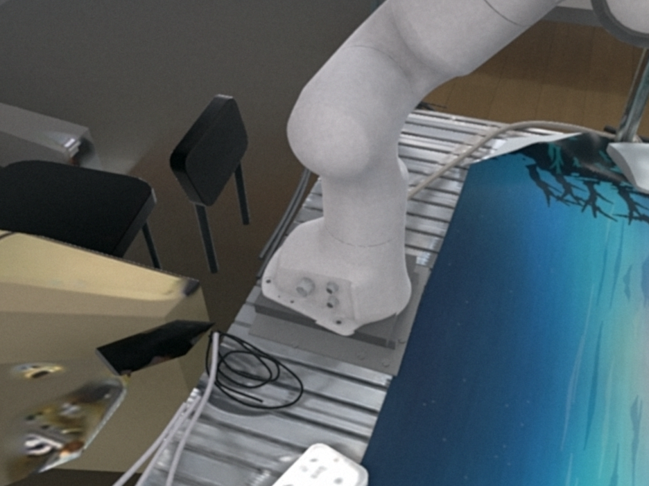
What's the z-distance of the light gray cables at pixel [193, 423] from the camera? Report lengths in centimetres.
81.0 centimetres.
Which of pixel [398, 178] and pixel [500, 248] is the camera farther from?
Pixel [500, 248].
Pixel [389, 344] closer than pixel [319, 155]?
No.
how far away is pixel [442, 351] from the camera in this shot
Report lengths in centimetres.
90.5 centimetres.
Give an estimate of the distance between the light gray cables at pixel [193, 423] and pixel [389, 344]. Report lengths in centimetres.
29.1 centimetres.
